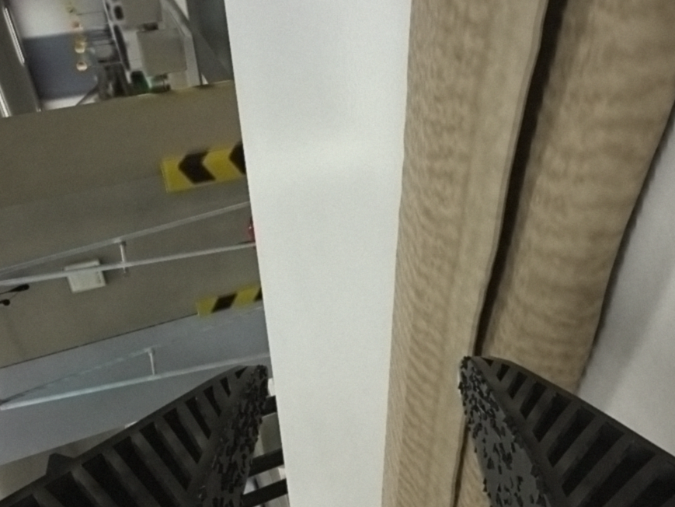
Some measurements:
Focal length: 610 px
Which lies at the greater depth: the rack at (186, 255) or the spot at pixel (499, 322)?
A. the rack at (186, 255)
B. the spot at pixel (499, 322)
A. the rack at (186, 255)
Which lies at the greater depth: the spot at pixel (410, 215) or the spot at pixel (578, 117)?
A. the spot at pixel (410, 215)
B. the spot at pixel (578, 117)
A. the spot at pixel (410, 215)
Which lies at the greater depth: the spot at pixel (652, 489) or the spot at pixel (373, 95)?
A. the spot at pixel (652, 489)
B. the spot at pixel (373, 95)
B. the spot at pixel (373, 95)
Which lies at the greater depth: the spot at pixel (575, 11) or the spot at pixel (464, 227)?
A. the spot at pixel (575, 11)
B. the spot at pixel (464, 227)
B. the spot at pixel (464, 227)
